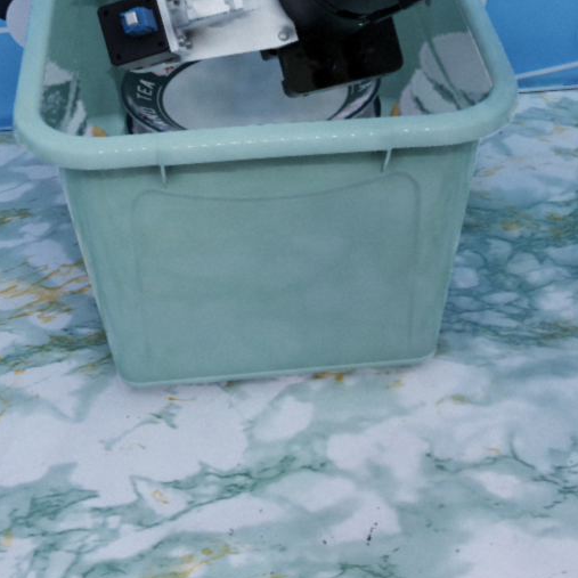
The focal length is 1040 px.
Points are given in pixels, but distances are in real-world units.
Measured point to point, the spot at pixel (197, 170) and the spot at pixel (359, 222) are 9 centimeters apart.
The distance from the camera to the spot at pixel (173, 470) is 59 centimeters.
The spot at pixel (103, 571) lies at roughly 54 centimeters from the camera.
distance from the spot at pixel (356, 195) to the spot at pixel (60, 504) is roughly 23 centimeters
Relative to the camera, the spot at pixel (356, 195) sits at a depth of 54 centimeters.
